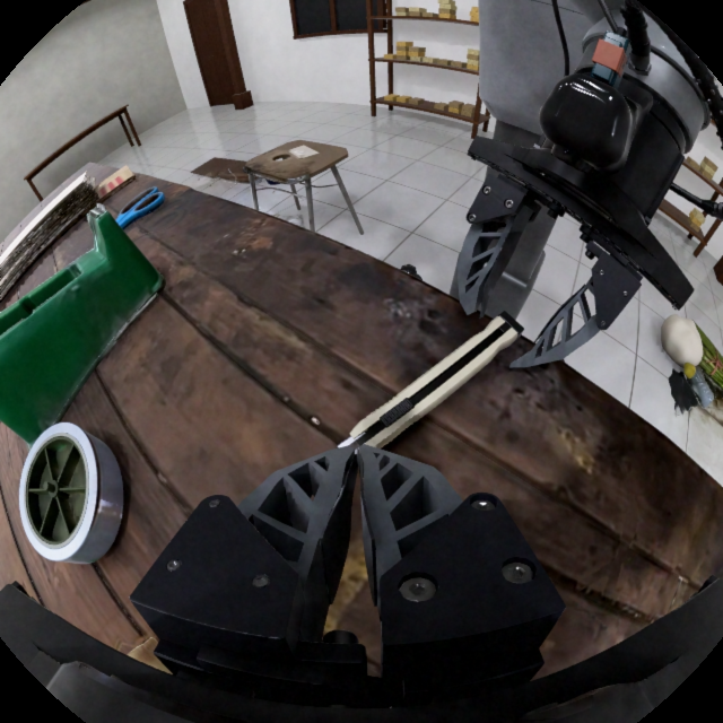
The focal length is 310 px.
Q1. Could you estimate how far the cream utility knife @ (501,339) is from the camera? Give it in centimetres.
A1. 18.7cm

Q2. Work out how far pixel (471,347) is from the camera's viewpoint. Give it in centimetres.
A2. 18.5cm

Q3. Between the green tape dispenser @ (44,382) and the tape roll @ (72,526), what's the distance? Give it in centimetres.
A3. 12.1cm

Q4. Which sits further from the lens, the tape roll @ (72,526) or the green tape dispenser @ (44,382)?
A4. the green tape dispenser

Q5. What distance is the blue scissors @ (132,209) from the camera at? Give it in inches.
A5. 12.5in

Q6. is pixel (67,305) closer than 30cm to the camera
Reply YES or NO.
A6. YES

